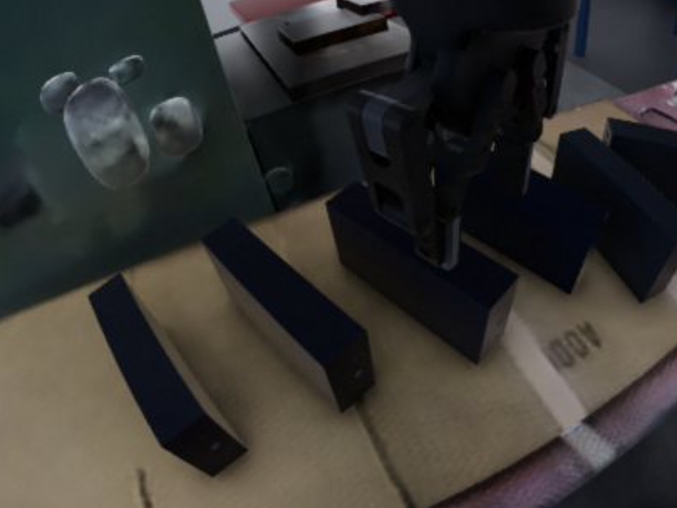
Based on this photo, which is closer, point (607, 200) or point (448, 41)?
point (448, 41)

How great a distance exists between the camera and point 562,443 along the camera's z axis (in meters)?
0.247

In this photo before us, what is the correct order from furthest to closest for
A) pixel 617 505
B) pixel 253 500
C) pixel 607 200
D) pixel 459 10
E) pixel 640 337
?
pixel 617 505 > pixel 607 200 > pixel 640 337 > pixel 253 500 > pixel 459 10

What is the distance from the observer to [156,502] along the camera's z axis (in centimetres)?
25.4

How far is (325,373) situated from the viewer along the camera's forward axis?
23.8 cm

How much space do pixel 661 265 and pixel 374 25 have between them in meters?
0.545

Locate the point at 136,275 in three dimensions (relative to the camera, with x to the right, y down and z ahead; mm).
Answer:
(-216, 25, 415)

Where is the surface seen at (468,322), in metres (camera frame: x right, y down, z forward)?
(0.086, 0.046, 0.267)

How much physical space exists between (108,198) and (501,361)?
0.395 meters

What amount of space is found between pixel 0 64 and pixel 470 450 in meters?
0.480

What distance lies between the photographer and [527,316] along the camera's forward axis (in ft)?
1.033

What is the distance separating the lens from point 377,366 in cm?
31.2

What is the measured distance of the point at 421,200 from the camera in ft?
0.492

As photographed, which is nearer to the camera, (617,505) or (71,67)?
(71,67)

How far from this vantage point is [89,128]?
271mm

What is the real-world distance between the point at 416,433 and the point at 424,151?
8.27 inches

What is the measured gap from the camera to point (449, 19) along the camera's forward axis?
0.377ft
